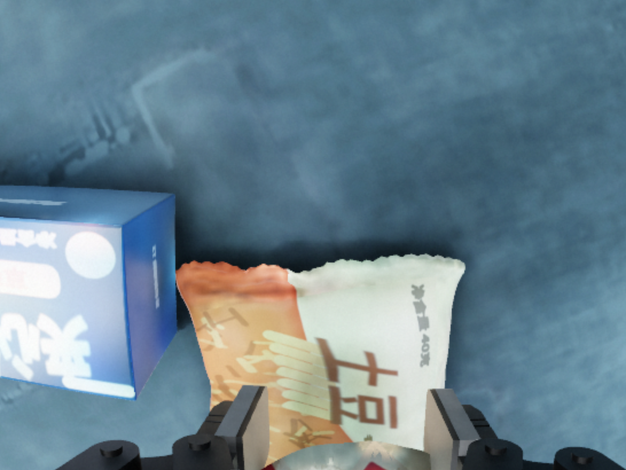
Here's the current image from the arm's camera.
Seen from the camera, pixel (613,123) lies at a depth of 6.8 inches.
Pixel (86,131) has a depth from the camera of 7.2 inches.
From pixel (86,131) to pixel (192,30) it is 2.1 inches.
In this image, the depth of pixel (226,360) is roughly 7.5 inches.
